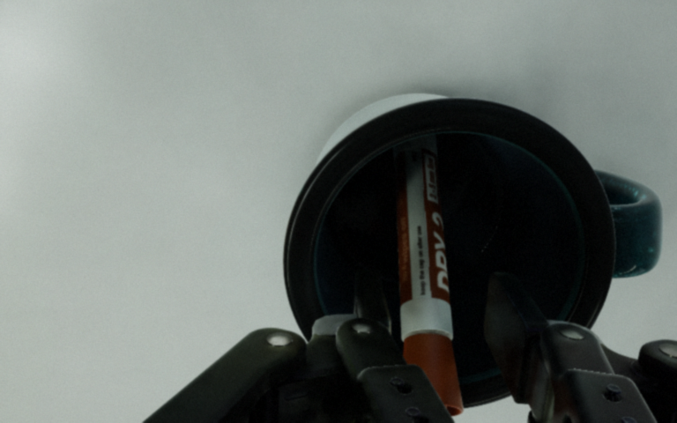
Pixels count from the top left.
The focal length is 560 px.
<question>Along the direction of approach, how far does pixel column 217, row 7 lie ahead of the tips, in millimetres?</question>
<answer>Roughly 95 millimetres.</answer>
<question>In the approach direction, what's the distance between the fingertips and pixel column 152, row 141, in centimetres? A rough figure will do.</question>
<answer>Roughly 10 centimetres.</answer>
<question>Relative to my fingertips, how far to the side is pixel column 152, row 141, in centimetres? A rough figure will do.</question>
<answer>Left: 11 centimetres.</answer>
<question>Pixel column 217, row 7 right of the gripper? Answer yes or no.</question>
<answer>No.</answer>
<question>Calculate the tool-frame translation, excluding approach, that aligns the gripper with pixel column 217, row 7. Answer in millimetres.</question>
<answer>Left: 81 millimetres and up: 93 millimetres.</answer>
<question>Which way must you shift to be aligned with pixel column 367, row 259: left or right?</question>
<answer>Left.</answer>
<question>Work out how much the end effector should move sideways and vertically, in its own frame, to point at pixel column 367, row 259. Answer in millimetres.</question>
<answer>Left: 16 millimetres and down: 18 millimetres.</answer>
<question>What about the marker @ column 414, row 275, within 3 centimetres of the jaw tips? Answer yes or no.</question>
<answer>Yes.</answer>
